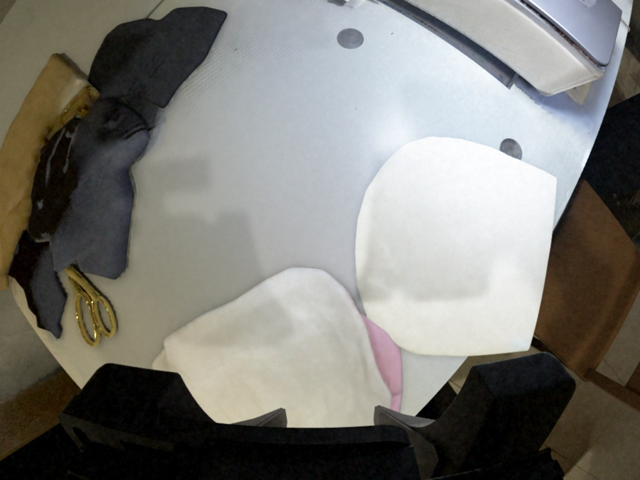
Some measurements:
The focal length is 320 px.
Q: I'd like the distance from the camera to the white fabric at (490, 225). Report lengths in inches. No need to be exact. Don't use digits.
A: ten inches
Q: Depth reading at point (153, 99), in inches? No need to be exact. Don't use digits.
A: eleven inches
Q: Estimate the true distance between the gold handled shears at (74, 282) and point (21, 48). Report lengths in inches. No need to be exact. Don't use digits.
A: eighteen inches
Q: Depth ordering question: point (335, 355) in front of point (21, 48) relative to the camera?
A: yes
